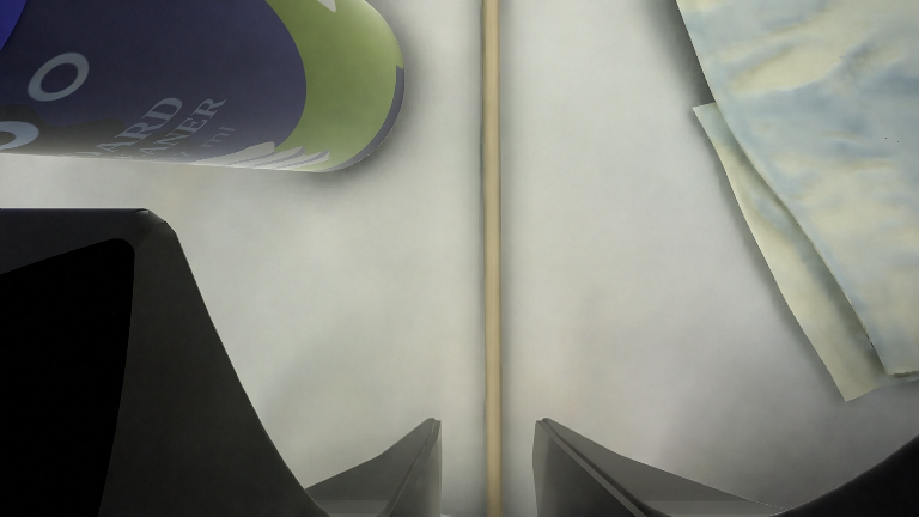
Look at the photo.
With respect to the gripper tips, the lateral displacement of the chopstick is 0.003 meters right.
In the left-right direction, the spot at (491, 437) is displaced from the claw by 0.004 meters right.
In the pointing direction, the distance still to close between the jaws and the chopstick is 0.099 meters.
Depth-wise, along the approach, the spot at (491, 437) lies in front of the fingers by 0.043 meters.
The fingertips would draw even with the spot at (500, 293) after a forward move of 0.065 meters.
Only counting the approach direction, the spot at (190, 2) is forward of the fingertip plane by 0.006 meters.
